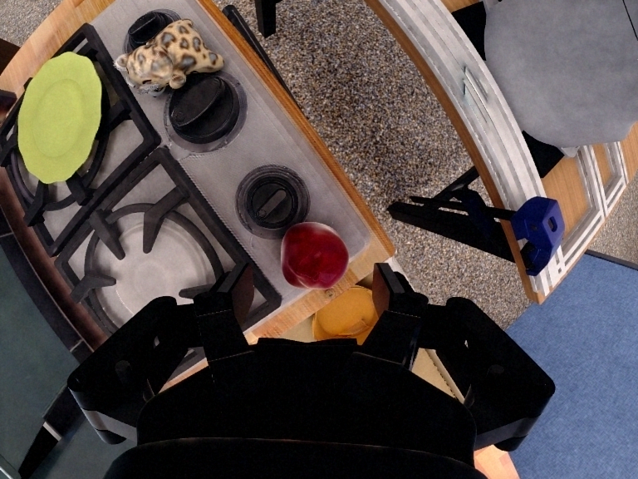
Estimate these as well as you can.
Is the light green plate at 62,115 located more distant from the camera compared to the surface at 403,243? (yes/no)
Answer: no
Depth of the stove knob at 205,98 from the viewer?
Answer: about 15.2 cm
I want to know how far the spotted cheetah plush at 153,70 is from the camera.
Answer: about 13.3 cm
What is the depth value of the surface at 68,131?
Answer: about 13.7 cm
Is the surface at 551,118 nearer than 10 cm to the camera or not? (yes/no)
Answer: no
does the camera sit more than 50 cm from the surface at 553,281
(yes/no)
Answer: no
